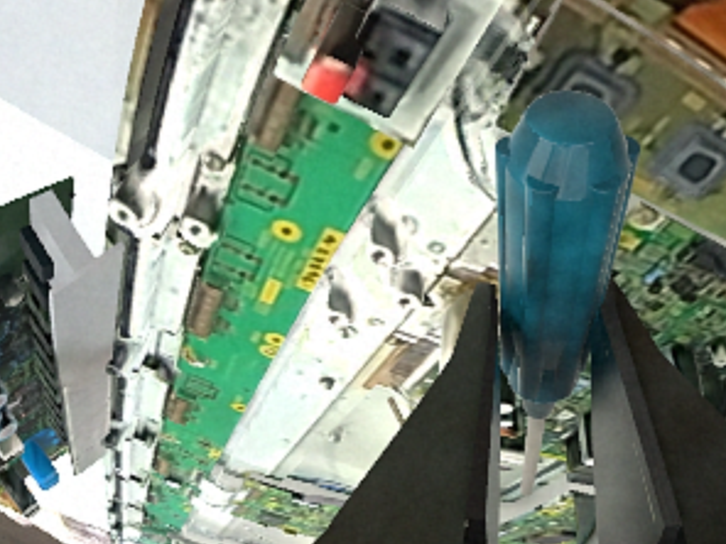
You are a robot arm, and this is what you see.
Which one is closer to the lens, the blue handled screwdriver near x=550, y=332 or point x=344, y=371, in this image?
The blue handled screwdriver near x=550, y=332 is closer.

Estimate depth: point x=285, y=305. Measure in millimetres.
Close to 229 mm.

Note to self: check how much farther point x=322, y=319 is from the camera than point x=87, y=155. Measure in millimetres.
That's about 61 mm.

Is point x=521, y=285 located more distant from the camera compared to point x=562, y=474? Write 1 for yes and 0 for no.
0

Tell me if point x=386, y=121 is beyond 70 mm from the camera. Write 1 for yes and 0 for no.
1

